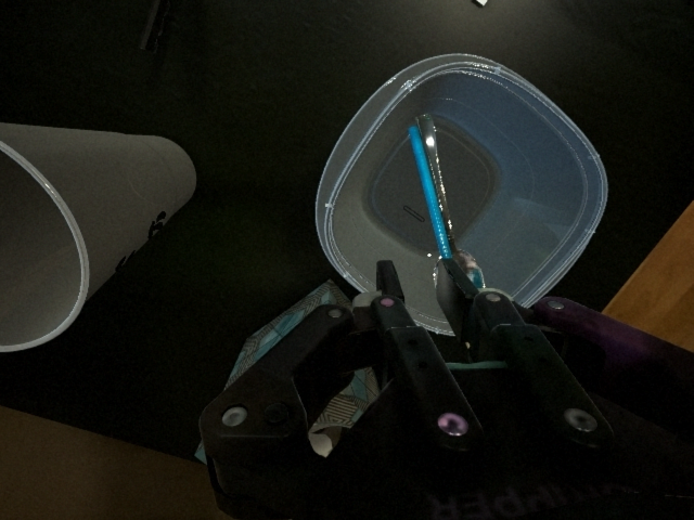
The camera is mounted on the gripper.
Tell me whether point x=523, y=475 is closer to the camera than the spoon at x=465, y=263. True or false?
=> True.
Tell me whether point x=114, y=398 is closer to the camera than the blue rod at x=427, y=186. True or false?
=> False.
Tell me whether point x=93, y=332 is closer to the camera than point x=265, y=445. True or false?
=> False.
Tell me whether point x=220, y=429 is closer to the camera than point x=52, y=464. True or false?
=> True.
